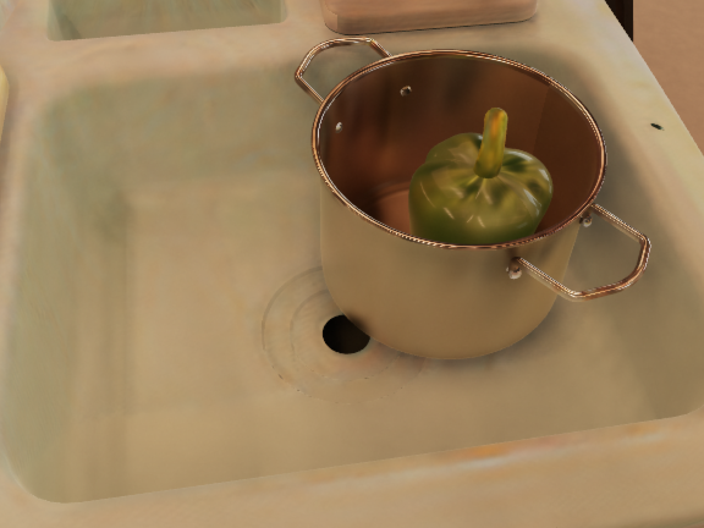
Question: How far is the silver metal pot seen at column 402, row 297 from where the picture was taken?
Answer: 10.8 in.

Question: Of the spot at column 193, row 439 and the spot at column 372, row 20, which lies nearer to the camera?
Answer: The spot at column 193, row 439.

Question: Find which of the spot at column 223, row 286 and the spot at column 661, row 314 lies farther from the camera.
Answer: The spot at column 223, row 286.

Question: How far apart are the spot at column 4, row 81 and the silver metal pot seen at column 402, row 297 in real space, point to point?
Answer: 6.2 in.

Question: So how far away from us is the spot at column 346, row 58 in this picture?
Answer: 12.6 in.

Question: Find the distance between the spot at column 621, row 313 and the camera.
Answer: 11.8 in.

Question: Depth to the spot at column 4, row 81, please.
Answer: 11.7 in.

